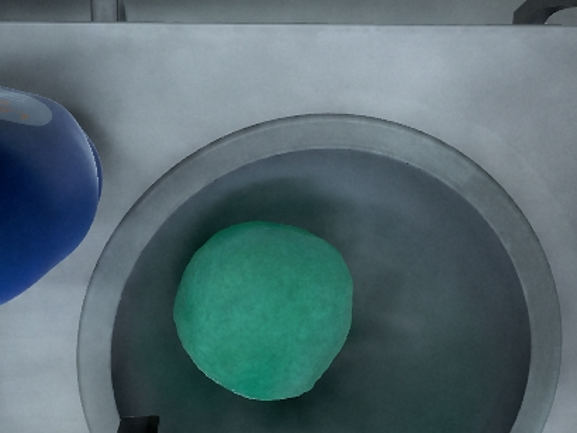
Input: For my lab report, what is the width of the green ball seen at (258, 318)?
Output: 6.3 cm
Input: Where along the depth axis is the green ball seen at (258, 318), counting from the camera?
Output: 29.2 cm
